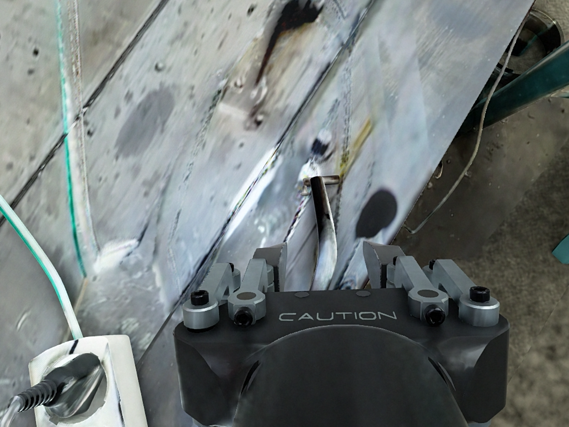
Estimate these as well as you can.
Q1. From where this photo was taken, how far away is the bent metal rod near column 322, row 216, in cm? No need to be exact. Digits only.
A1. 27

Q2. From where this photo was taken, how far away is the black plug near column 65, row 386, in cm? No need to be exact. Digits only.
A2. 22

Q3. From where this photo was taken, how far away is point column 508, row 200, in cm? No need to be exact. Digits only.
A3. 88

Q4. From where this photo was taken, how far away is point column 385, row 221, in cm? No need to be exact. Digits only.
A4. 28

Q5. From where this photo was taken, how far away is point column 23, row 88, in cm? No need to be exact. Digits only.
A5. 32

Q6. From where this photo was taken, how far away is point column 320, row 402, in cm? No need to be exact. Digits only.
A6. 7

